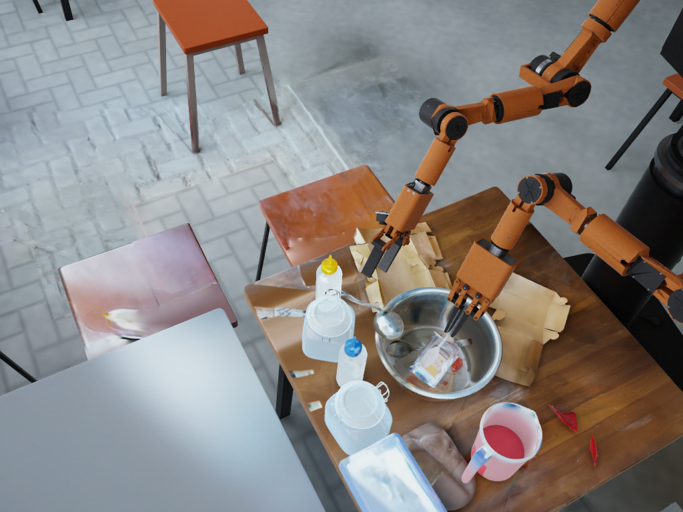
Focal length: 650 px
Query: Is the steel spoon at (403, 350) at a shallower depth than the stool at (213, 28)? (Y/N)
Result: Y
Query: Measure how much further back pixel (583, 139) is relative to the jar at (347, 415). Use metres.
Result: 1.61m
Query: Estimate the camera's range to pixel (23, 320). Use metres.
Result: 2.12m
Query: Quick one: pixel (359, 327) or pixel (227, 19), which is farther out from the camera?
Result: pixel (227, 19)
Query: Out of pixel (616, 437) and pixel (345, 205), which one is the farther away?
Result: pixel (345, 205)
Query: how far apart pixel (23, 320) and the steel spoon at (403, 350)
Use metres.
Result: 1.36m
